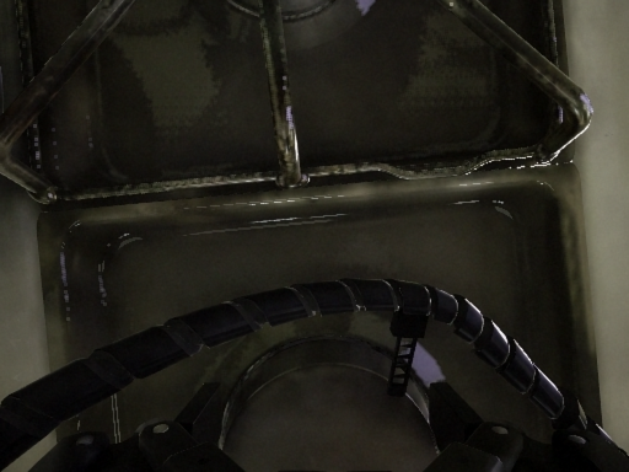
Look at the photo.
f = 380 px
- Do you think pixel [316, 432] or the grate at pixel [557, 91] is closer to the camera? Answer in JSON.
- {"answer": "grate at pixel [557, 91]"}
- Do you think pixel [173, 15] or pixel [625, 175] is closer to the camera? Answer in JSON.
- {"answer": "pixel [625, 175]"}
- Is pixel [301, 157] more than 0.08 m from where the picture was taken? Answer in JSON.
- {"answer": true}
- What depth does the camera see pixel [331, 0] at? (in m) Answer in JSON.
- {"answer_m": 0.17}
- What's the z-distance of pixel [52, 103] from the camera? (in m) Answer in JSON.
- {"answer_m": 0.16}
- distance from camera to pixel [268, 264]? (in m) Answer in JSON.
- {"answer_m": 0.18}
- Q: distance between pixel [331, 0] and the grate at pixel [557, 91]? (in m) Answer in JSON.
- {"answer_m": 0.10}
